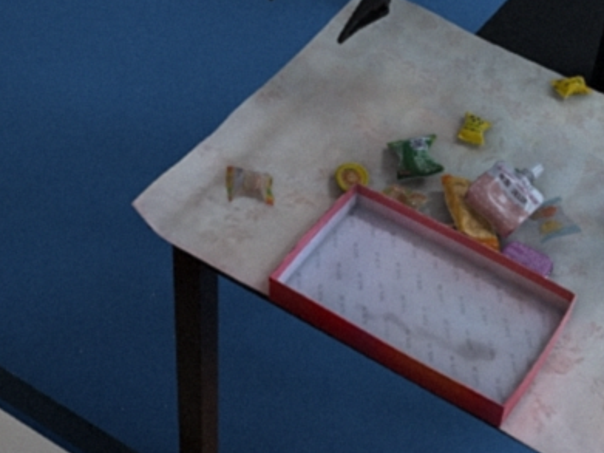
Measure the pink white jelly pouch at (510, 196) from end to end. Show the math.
Actual span ≈ 7.1 cm
Edges: (485, 171), (529, 215)
Span in the image = √((529 − 485)² + (215 − 171)²) = 62 px
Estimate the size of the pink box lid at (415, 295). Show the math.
Actual span ≈ 29.4 cm
Edges: (304, 235), (542, 363)
Span in the image = √((542 − 304)² + (363 − 235)²) = 270 px
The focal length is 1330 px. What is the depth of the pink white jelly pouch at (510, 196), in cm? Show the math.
Depth = focal length × actual span / span in the image = 1330 × 7.1 / 62 = 152.3 cm
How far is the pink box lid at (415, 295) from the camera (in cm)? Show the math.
Depth = focal length × actual span / span in the image = 1330 × 29.4 / 270 = 144.8 cm
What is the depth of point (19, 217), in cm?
220.9
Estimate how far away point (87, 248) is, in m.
2.176
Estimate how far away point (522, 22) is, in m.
2.354
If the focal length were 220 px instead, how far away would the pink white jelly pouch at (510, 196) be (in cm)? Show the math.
Depth = focal length × actual span / span in the image = 220 × 7.1 / 62 = 25.2 cm
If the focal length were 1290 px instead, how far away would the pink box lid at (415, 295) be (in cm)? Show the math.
Depth = focal length × actual span / span in the image = 1290 × 29.4 / 270 = 140.5 cm
